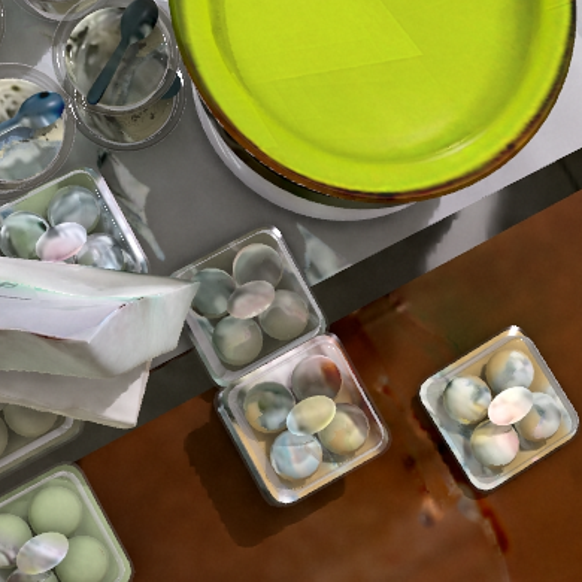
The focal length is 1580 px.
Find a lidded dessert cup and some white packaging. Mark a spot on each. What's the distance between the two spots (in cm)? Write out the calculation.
Lidded dessert cup: at (127, 72), depth ~ 99.0 cm
White packaging: at (97, 370), depth ~ 86.4 cm
Offset across the image ~ 18.0 cm
Depth offset = 99.0 - 86.4 = 12.6 cm
Total distance = sqrt(offset across the image**2 + depth offset**2) = sqrt(18.0**2 + 12.6**2) = 22.0 cm
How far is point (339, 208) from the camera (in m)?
1.03
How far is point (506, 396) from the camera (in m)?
1.05
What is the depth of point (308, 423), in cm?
99.0
